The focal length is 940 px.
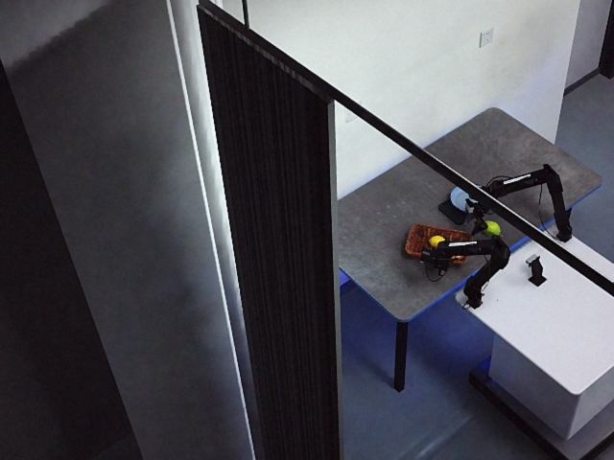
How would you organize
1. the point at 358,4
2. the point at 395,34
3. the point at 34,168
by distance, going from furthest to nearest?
the point at 395,34
the point at 358,4
the point at 34,168

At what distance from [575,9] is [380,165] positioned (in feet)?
4.756

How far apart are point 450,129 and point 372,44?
3.214ft

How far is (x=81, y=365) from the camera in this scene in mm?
4173

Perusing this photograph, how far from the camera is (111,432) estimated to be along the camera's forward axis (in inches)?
181.19

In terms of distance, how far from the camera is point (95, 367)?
424.4 cm

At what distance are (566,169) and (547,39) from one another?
808mm

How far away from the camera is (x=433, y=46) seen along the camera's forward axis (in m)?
4.507

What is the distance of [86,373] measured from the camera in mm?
4228

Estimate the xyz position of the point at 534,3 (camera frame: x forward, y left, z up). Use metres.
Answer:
(4.855, -1.181, 1.176)

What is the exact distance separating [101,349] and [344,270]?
1.169m

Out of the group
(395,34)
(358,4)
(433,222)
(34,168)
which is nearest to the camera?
(34,168)

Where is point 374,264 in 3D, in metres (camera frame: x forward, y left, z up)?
(4.409, -0.318, -0.165)

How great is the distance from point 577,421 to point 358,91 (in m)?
1.825

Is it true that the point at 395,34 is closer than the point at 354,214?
Yes

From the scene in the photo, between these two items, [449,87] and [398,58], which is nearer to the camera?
[398,58]

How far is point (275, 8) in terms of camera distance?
3.711 m

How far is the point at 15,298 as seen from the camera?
3.696 meters

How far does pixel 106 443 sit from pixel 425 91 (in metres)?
2.355

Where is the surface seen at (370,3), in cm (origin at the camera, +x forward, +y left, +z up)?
(405.1, -27.6, 98.1)

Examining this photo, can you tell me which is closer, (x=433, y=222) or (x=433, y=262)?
(x=433, y=262)

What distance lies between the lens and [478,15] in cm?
460.1

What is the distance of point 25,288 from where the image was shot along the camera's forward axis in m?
3.699
